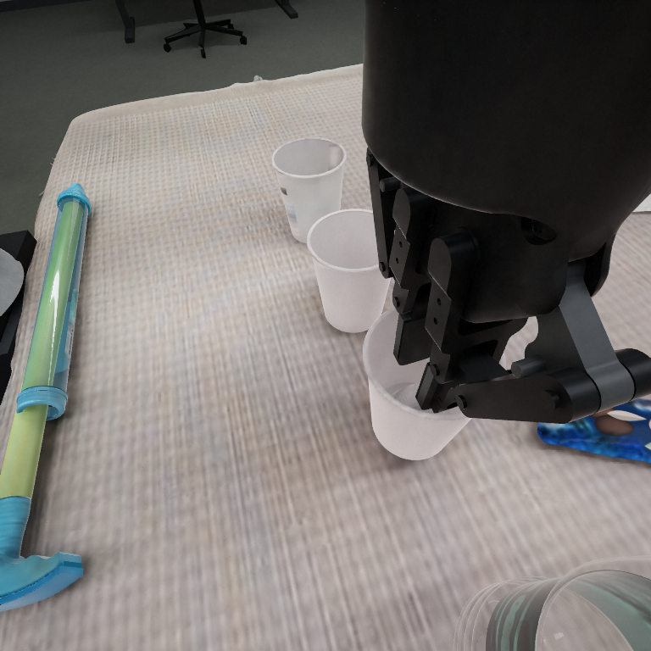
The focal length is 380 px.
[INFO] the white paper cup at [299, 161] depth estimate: 374 millimetres
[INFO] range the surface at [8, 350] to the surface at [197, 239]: 195 millimetres
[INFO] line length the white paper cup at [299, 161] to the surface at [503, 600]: 365 millimetres
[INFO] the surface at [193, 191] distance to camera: 464 millimetres
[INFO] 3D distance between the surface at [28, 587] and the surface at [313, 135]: 545 millimetres
